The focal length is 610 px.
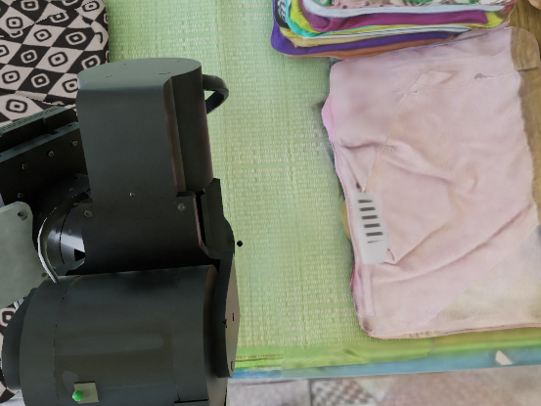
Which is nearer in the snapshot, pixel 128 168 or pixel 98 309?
pixel 98 309

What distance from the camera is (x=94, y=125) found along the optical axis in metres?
0.260

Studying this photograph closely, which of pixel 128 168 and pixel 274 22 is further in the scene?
pixel 274 22

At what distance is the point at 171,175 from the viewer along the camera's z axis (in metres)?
0.268

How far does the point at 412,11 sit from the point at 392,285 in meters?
0.334

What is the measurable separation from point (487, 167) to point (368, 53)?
219 millimetres

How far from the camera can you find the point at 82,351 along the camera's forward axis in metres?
0.237

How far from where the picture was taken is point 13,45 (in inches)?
33.13

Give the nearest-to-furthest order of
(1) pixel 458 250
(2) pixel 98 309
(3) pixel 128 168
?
(2) pixel 98 309
(3) pixel 128 168
(1) pixel 458 250

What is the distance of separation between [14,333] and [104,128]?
87mm

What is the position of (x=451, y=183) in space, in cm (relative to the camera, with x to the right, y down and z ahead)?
(23.3, -2.5, 77.2)

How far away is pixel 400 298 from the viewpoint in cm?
76.2

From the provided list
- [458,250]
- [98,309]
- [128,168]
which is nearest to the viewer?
[98,309]

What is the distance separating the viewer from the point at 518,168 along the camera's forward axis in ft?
2.515

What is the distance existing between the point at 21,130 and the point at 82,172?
41 mm

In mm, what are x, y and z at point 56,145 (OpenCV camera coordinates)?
(-121, -34, 362)

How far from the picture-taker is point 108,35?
840 millimetres

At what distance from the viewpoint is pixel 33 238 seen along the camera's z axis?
0.355 m

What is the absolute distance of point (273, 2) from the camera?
2.634ft

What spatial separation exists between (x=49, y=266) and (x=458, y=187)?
1.999 ft

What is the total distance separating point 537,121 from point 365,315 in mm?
337

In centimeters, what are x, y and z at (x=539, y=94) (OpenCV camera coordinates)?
(35.3, -14.2, 76.7)

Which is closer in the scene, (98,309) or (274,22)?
(98,309)
